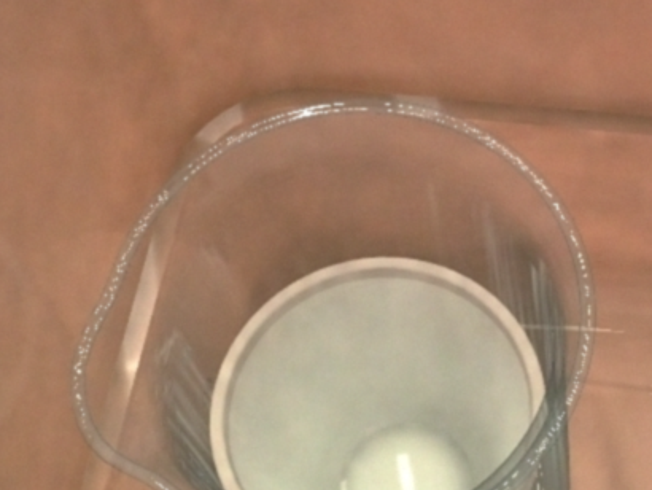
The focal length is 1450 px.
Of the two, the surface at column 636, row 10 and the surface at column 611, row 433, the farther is the surface at column 611, row 433.
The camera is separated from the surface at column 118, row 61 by 0.193 m.
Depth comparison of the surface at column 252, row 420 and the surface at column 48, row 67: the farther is the surface at column 252, row 420.
